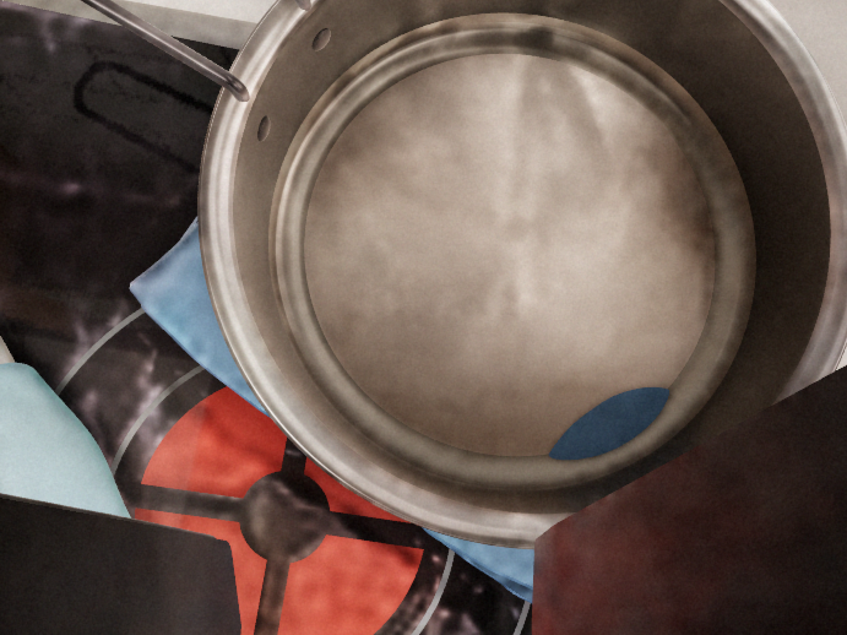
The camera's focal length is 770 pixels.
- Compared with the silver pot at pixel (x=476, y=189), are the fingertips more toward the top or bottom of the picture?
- Bottom
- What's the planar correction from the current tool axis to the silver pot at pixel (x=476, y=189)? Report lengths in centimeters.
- Right 0.9 cm and up 2.1 cm
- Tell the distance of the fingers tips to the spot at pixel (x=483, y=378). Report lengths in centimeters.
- 6.2 cm
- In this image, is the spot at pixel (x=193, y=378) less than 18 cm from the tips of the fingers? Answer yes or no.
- Yes
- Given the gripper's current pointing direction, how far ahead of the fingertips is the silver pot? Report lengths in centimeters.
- 7.8 cm
